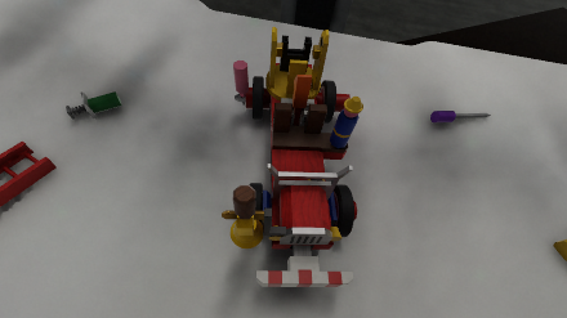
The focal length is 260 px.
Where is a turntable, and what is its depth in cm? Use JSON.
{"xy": [285, 71], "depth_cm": 29.4}
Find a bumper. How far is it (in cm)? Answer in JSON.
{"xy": [299, 274], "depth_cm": 19.5}
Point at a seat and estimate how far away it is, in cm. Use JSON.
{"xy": [282, 133], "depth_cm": 25.1}
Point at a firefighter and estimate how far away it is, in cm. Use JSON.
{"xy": [351, 108], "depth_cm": 20.7}
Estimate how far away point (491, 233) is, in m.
0.27
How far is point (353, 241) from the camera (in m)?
0.26
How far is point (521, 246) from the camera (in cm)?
26.3
